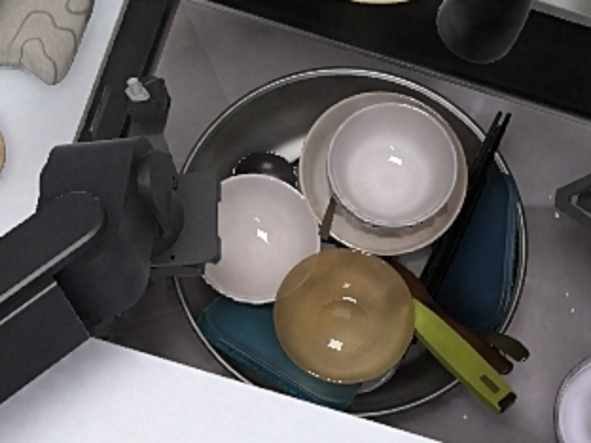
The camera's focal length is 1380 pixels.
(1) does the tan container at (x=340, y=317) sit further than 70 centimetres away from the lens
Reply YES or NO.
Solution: YES
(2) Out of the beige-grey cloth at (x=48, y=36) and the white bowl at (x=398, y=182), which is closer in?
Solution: beige-grey cloth
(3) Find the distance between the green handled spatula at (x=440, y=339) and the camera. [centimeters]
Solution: 115.3
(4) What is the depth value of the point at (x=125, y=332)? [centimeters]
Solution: 120.9
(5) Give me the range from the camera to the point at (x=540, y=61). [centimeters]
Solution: 121.6
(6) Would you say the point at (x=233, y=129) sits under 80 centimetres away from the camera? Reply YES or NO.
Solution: NO
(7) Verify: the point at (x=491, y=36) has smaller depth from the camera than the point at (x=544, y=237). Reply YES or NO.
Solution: YES
